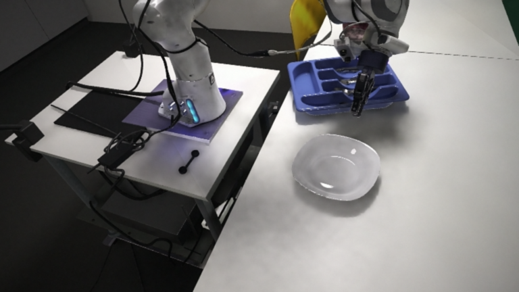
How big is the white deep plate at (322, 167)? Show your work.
Real span ~ 21.0 cm
Edges: (298, 152), (375, 181)
Span in the image = sqrt((375 - 298)**2 + (181 - 152)**2) = 82 px
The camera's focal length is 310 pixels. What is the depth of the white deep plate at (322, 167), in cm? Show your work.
Depth = focal length * real span / span in the image = 310 * 21.0 / 82 = 79.4 cm
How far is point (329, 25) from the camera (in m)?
1.421
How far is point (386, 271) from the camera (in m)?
0.642
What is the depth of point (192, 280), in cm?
141.6
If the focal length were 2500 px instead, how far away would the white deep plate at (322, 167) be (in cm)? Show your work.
Depth = focal length * real span / span in the image = 2500 * 21.0 / 82 = 640.2 cm
